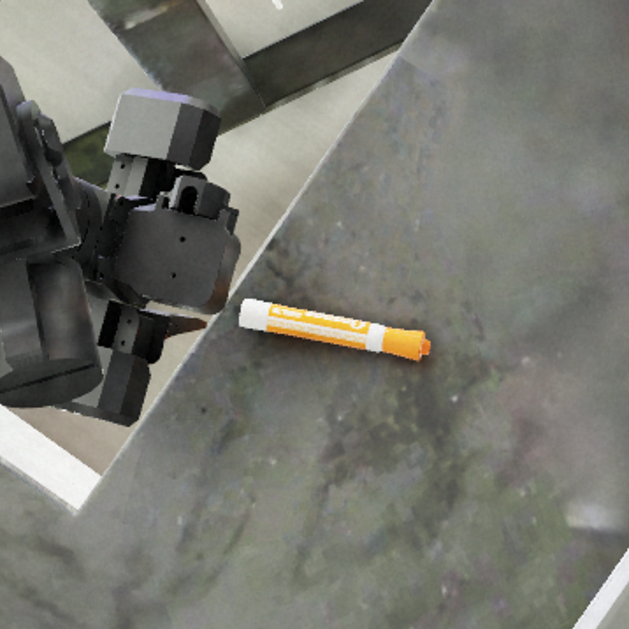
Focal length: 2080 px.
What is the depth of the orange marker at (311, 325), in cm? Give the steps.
True size ≈ 9.0 cm
Edge pixels: (240, 311), (382, 340)
Size in pixels = √((382 − 240)² + (340 − 311)²) = 145 px
Depth = focal length × true size / size in pixels = 2080 × 9.0 / 145 = 129.1 cm
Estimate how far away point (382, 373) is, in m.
1.295
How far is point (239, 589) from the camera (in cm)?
128.7
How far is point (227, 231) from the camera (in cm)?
110.8
